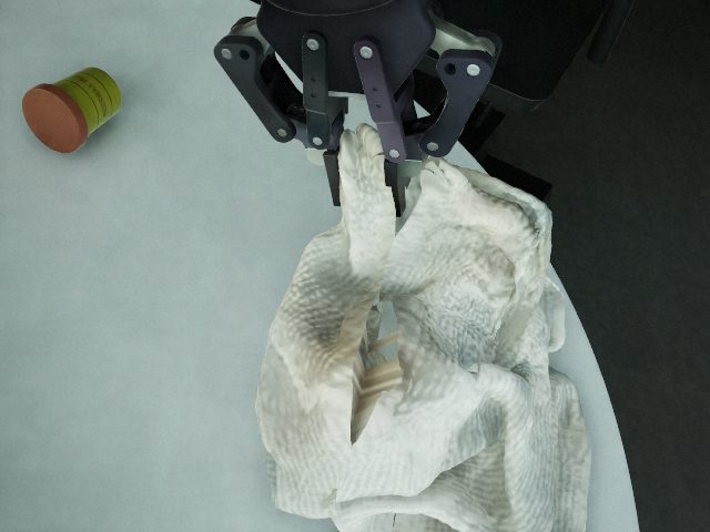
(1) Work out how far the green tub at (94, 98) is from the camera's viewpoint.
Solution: ~522 mm.
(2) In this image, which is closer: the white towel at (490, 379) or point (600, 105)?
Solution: The white towel at (490, 379).
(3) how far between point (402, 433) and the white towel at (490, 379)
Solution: ~52 mm.
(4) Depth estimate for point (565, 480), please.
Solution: ~406 mm.
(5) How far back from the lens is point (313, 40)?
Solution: ~324 mm.
